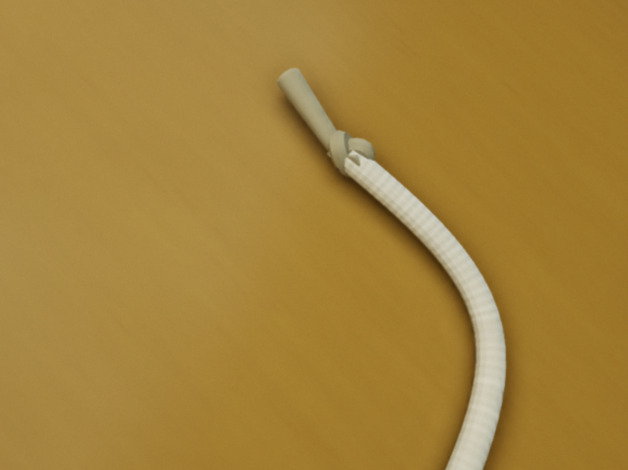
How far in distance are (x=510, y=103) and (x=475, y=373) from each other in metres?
0.07

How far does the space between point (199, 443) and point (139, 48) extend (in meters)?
0.08

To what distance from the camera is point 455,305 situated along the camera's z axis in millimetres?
123

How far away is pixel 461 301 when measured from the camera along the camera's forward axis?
0.12m

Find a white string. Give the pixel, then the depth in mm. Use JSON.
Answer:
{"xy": [491, 378], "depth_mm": 113}

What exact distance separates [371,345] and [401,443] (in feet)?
0.06

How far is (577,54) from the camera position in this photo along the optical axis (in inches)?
6.42

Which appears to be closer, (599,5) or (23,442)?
(23,442)

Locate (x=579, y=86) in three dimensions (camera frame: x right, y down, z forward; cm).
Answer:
(7.3, -4.1, 15.9)

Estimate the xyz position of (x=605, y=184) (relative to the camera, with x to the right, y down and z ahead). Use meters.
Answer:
(0.074, -0.013, 0.148)

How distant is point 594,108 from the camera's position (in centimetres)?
15.7

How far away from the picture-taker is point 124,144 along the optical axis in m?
0.11

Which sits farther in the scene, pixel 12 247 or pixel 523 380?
pixel 523 380

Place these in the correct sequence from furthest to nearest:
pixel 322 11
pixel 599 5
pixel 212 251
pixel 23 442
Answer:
pixel 599 5, pixel 322 11, pixel 212 251, pixel 23 442

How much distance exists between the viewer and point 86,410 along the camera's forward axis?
9.5 cm

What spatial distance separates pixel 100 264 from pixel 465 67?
10.3 centimetres

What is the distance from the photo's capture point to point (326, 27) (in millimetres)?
140

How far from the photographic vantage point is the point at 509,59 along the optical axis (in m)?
0.15
